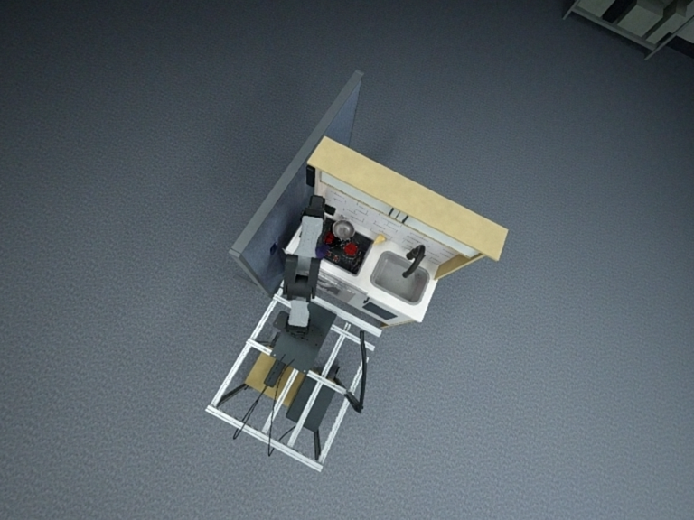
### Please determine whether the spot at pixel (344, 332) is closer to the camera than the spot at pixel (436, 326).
yes

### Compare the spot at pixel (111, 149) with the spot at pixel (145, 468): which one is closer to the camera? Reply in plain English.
Looking at the spot at pixel (111, 149) and the spot at pixel (145, 468), the camera sits closer to the spot at pixel (145, 468).

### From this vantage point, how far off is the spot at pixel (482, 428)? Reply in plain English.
From the viewpoint of this photo, the spot at pixel (482, 428) is 1.68 m away.

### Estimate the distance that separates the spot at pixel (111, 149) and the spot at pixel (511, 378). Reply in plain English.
The vector from the spot at pixel (111, 149) to the spot at pixel (511, 378) has a length of 3.11 m.

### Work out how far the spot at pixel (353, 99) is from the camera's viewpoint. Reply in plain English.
The spot at pixel (353, 99) appears at a camera distance of 1.34 m.

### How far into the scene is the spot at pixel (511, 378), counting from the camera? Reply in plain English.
The camera depth at the spot at pixel (511, 378) is 1.79 m.

